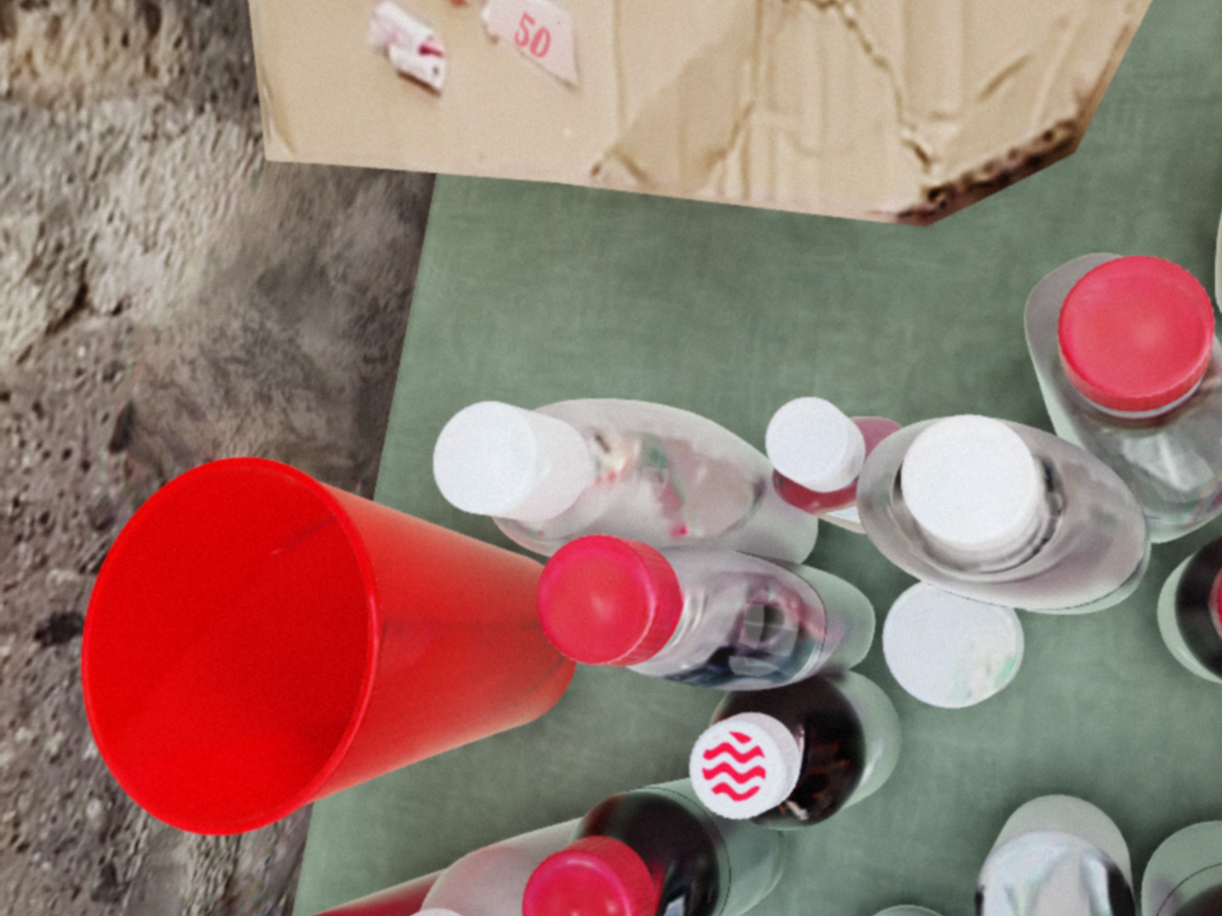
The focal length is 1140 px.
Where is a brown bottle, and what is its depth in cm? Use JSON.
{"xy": [844, 734], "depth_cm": 31.9}
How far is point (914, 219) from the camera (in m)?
0.28
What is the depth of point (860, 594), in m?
0.40
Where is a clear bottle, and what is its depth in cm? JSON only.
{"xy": [705, 598], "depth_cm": 29.4}
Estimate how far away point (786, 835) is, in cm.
40.4
